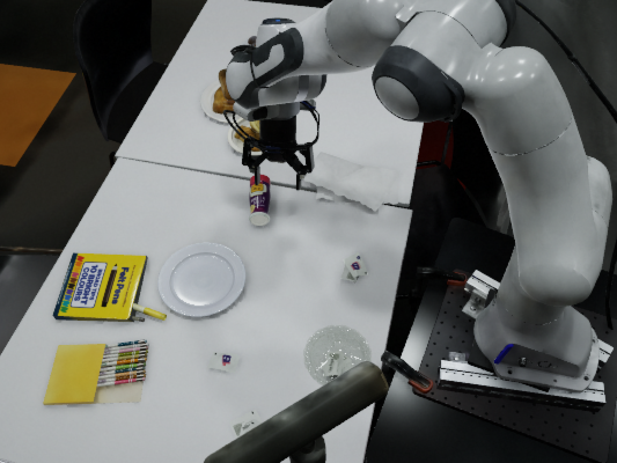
Query: Please report the distance between the lens and the white crumpled sheet located at (337, 183). Answer in m. No need to be exact.
Result: 1.5m
Query: Find the distance between the surface at (487, 339) and the camera. Answer in m. No need to be exact.
Result: 1.1m
Query: What's the distance between the container located at (261, 208) and the surface at (115, 396), in m? No need to be exact.
Result: 0.5m
Query: In this picture, how far from the camera is the empty white plate located at (183, 283), in m? No need to be exact.
Result: 1.4m
